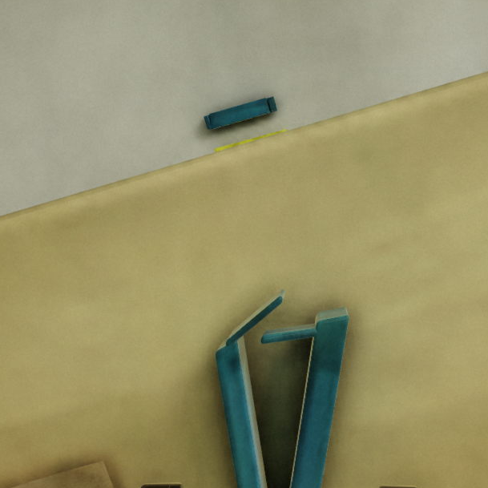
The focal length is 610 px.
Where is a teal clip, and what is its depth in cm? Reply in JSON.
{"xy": [226, 118], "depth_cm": 52.0}
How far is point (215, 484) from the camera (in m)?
0.142
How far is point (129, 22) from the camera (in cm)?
51.3
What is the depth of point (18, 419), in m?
0.139
